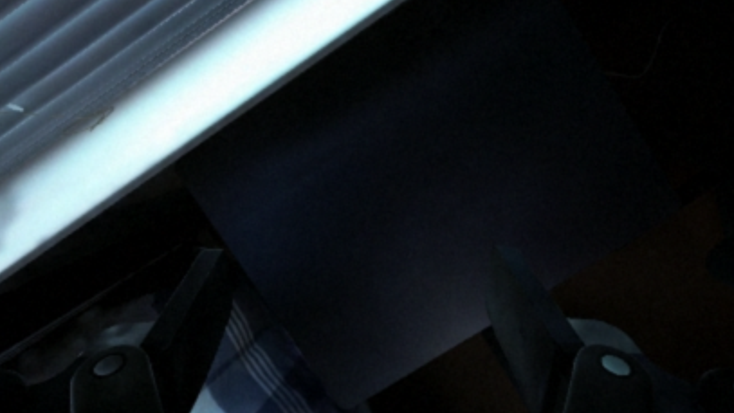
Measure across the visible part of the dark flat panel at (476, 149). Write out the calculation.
Real span ≈ 47.9 cm
Edges: (261, 293), (602, 66)
Span in the image = sqrt((602 - 261)^2 + (293 - 66)^2) = 410 px
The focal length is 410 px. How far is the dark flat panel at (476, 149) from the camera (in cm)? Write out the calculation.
Depth = focal length * real span / span in the image = 410 * 47.9 / 410 = 47.9 cm
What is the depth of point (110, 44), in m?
0.19
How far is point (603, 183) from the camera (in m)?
0.48
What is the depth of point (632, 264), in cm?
117.1
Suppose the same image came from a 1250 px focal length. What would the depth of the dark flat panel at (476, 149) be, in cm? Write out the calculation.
Depth = focal length * real span / span in the image = 1250 * 47.9 / 410 = 146.0 cm
